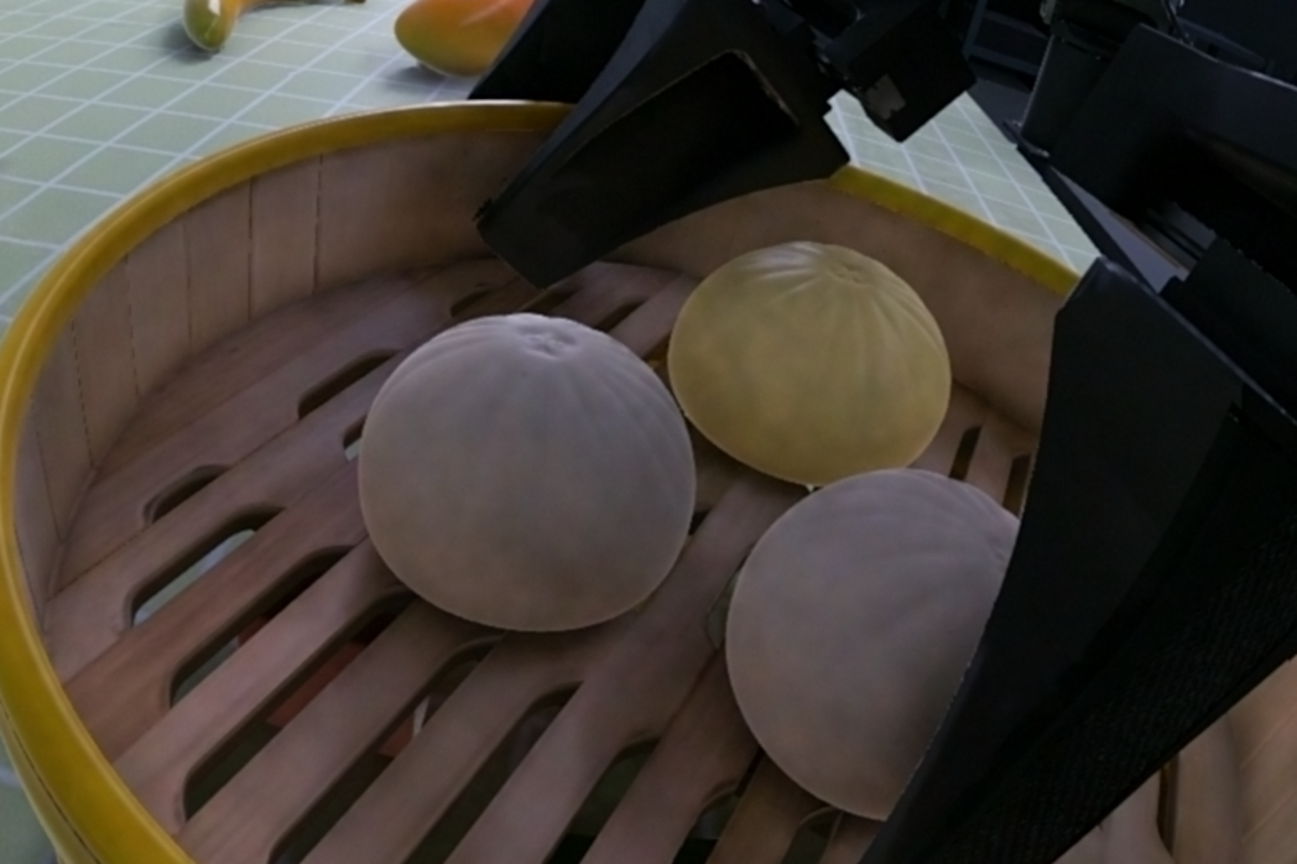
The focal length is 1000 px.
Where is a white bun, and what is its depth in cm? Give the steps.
Position in the image: (549, 416)
Opposite edges: (359, 472), (694, 472)
Span in the image = 694 - 359 = 335 px
True span ≈ 4.8 cm
Depth = focal length × true span / span in the image = 1000 × 4.8 / 335 = 14.3 cm
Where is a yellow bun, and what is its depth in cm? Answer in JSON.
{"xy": [799, 373], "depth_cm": 16.8}
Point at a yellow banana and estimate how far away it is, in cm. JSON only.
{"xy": [213, 14], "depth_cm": 49.3}
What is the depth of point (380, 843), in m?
0.11
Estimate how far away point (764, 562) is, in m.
0.13
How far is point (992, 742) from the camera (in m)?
0.08
